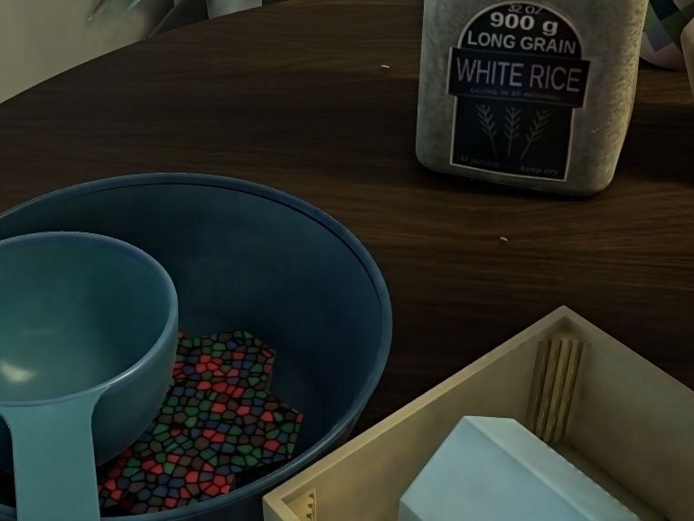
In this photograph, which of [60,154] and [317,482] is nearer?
[317,482]

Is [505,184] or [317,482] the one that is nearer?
[317,482]

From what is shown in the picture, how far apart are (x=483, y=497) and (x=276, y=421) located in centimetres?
11.3

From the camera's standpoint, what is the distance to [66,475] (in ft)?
0.91

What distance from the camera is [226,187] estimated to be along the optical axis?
40.3cm

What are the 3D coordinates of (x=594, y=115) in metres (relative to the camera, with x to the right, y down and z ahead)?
(0.116, -0.068, 0.467)

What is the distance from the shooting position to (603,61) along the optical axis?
1.473 ft

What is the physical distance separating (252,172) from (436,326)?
149 mm

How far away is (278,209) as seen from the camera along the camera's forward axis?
1.295 ft

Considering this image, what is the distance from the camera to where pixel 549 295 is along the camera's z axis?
0.45 metres

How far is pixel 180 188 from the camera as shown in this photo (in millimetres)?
404

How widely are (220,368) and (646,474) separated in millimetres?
162

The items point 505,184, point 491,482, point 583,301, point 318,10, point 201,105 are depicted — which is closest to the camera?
point 491,482

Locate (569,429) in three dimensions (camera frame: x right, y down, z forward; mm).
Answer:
(82, 62, 367)

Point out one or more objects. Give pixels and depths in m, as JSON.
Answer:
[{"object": "multicoloured mosaic", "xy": [256, 448], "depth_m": 0.356}]

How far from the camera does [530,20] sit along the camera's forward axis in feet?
1.46

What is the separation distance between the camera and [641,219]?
489 millimetres

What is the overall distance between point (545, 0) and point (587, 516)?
0.26 m
